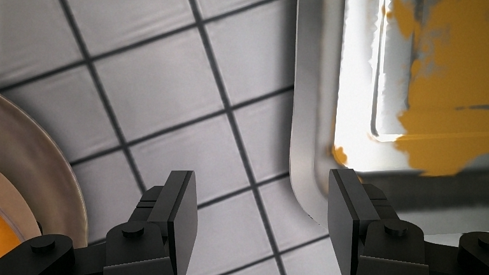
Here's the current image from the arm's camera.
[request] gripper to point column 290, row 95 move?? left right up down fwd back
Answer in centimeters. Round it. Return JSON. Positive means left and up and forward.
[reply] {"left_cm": -1, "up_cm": 2, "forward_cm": 7}
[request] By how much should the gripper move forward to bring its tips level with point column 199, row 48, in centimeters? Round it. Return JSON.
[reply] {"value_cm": 7}
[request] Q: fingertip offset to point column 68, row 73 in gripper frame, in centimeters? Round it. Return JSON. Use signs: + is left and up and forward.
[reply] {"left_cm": 8, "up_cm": 3, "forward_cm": 6}
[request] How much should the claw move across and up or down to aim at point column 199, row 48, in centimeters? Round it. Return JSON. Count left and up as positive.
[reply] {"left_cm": 3, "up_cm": 4}
